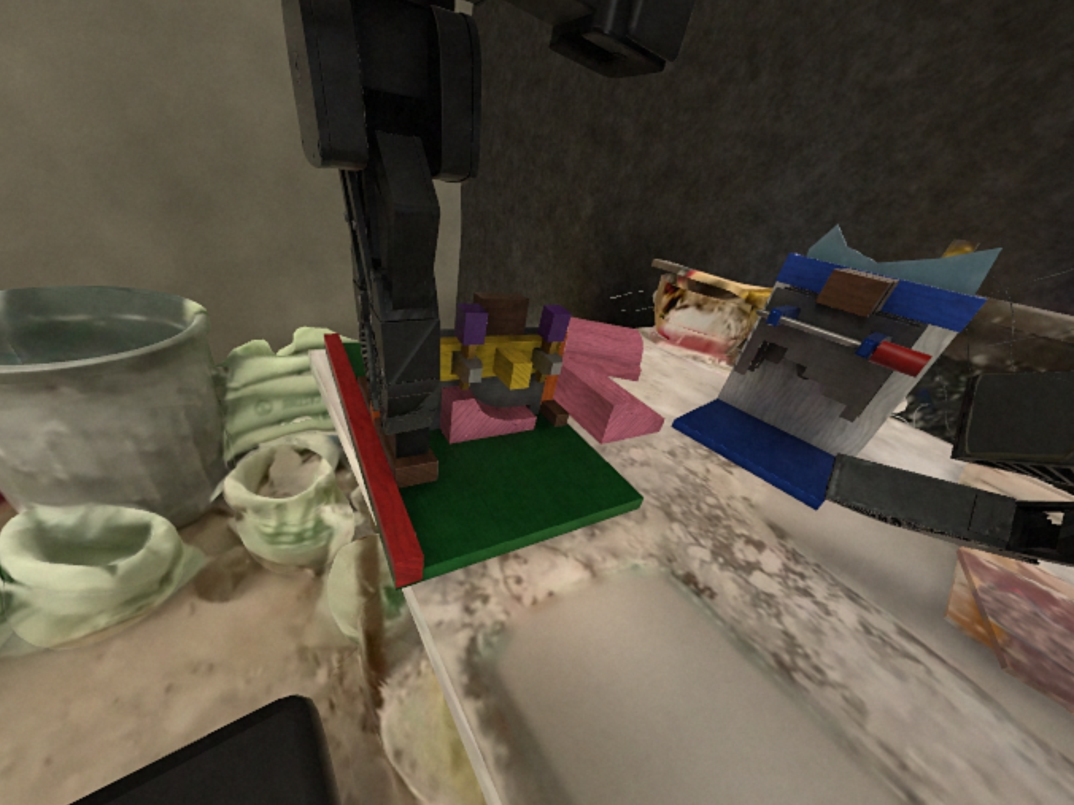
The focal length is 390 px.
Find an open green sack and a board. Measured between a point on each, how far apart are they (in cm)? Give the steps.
Open green sack: at (320, 521), depth: about 97.0 cm
Board: at (458, 527), depth: about 21.5 cm
Difference across the image: about 49.9 cm
Depth difference = 97.0 - 21.5 = 75.5 cm
Distance = sqrt(difference across the image^2 + depth difference^2) = sqrt(49.9^2 + 75.5^2) = 90.5 cm
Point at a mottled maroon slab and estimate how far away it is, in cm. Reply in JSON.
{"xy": [1063, 639], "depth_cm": 22.4}
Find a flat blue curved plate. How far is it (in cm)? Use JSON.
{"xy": [949, 272], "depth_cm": 28.3}
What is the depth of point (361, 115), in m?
0.12
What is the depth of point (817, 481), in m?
0.32
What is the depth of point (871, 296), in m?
0.27
